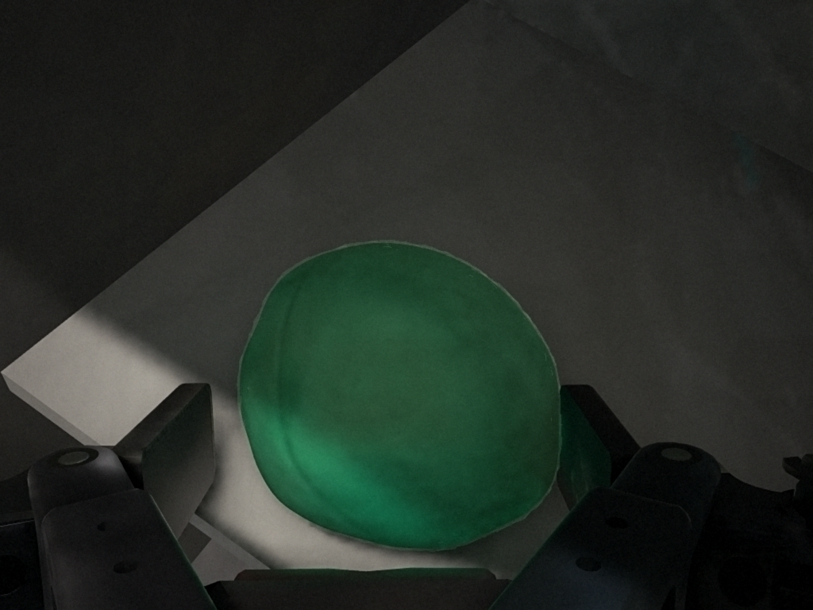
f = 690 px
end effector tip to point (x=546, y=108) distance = 17 centimetres
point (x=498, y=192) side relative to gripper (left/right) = Right
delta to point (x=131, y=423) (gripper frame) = 6 centimetres left, 0 centimetres down, 1 centimetre forward
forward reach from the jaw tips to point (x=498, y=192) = 9 centimetres
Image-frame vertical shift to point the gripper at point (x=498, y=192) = Up
